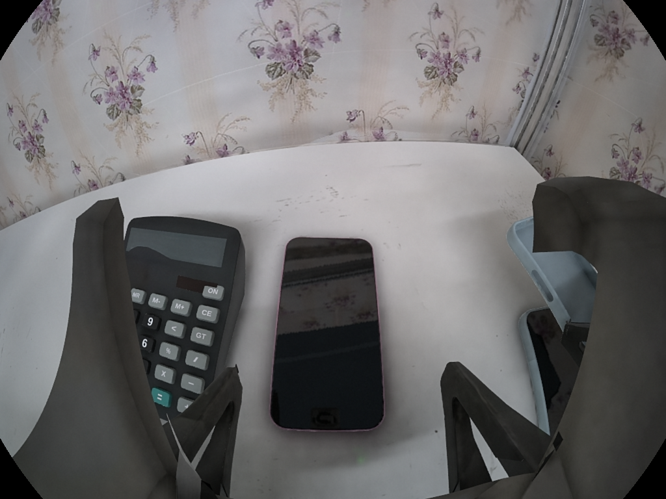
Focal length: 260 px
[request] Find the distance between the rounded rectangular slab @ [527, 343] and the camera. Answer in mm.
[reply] 163 millimetres
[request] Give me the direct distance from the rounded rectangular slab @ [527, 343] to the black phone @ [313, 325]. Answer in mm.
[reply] 171 millimetres
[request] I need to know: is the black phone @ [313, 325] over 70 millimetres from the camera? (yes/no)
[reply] yes
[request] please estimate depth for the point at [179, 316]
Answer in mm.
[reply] 157 millimetres
